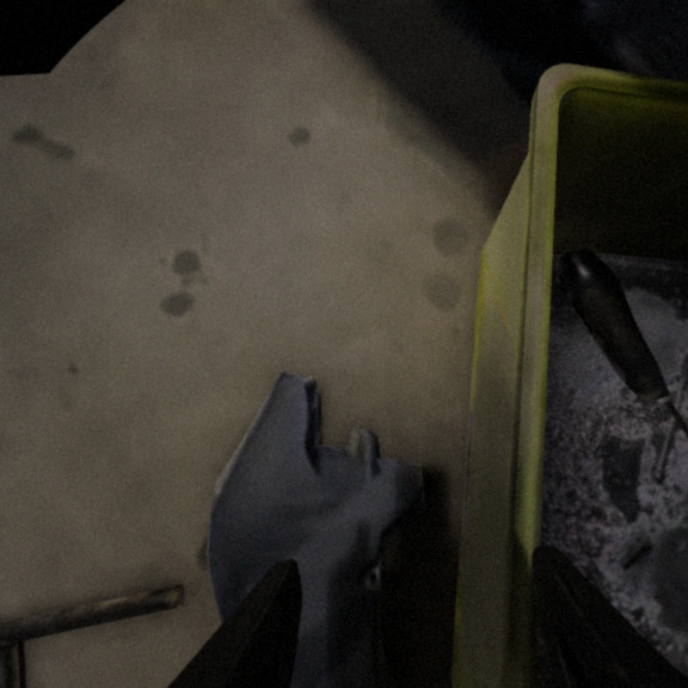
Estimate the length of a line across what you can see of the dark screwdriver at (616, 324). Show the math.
Real size ≈ 13.1 cm
Edge pixels: (568, 252), (664, 397)
Size in the image = √((664 − 568)² + (397 − 252)²) = 174 px
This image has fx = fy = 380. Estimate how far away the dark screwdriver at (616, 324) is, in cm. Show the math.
Distance = focal length × real size / size in the image = 380 × 13.1 / 174 = 28.6 cm
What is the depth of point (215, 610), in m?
0.27
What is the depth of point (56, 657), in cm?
25.8
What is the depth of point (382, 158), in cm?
32.6
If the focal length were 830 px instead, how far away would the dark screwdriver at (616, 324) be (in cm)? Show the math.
Distance = focal length × real size / size in the image = 830 × 13.1 / 174 = 62.5 cm
